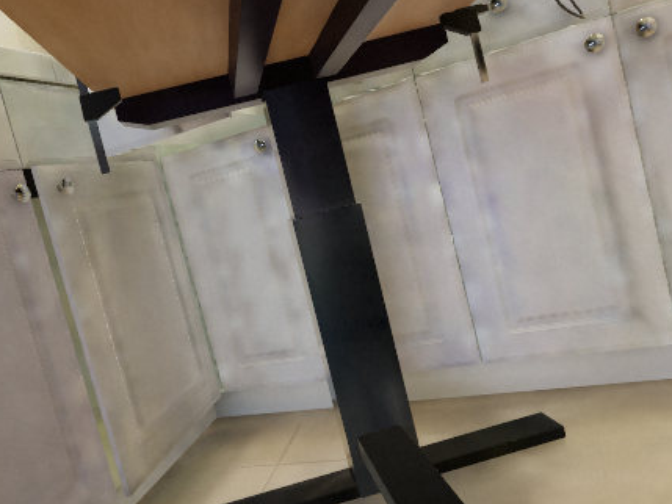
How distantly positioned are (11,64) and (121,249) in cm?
38.9

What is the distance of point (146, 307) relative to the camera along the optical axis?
3.553ft

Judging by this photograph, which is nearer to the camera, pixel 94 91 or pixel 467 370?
pixel 94 91

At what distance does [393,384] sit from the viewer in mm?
912

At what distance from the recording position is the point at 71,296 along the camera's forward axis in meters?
0.884

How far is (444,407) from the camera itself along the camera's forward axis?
4.062ft

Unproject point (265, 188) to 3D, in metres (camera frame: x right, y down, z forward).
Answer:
(-0.162, -0.143, 1.192)

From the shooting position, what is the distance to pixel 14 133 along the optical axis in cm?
85.0

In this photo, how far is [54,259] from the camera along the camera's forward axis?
1378mm

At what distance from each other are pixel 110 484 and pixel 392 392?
1.706ft

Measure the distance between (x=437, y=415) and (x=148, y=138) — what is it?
0.839 meters

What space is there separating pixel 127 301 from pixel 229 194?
343 mm

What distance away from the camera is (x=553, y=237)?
3.529 feet

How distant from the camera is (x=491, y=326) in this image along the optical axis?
113.6 centimetres

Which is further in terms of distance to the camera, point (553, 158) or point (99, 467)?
point (553, 158)

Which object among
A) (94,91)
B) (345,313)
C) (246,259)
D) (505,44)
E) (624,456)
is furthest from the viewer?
(246,259)

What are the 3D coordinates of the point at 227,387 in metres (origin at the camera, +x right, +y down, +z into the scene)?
(-0.272, 0.335, 1.317)
